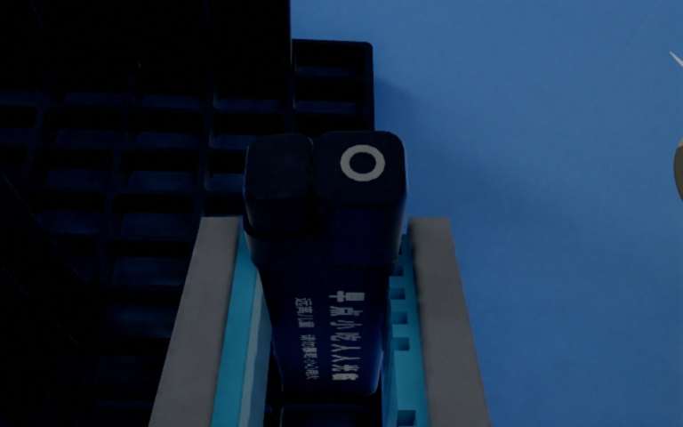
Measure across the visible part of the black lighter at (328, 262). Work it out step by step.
Physical span: about 1.9 cm
Endpoints: (252, 262), (396, 262)
Span in the image = 396 - 252 = 144 px
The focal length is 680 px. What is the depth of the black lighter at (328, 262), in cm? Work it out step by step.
Distance from the camera = focal length * physical span / span in the image = 680 * 1.9 / 144 = 9.0 cm
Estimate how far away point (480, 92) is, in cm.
20.0
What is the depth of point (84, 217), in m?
0.170
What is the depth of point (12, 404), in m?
0.113
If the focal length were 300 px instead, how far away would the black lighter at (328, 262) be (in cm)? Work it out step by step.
Distance from the camera = focal length * physical span / span in the image = 300 * 1.9 / 144 = 4.0 cm
